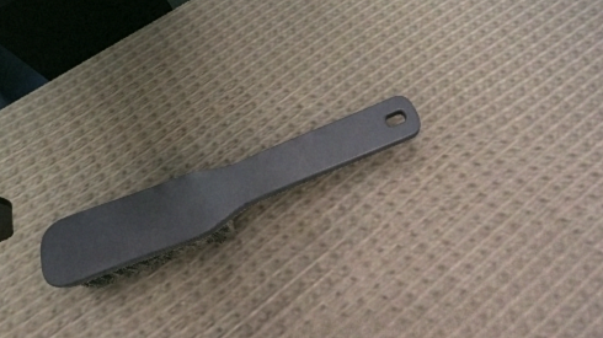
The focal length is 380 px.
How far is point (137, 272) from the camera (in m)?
0.216
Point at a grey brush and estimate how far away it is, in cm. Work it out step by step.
Pixel: (144, 221)
Opposite edges: (42, 268), (419, 130)
Size in pixels = √((419 - 42)² + (268 - 130)²) = 401 px
Actual size ≈ 20.5 cm
Distance from the camera = focal length · actual size / size in pixels = 380 · 20.5 / 401 = 19.4 cm
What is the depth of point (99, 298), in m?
0.216
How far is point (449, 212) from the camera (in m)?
0.220
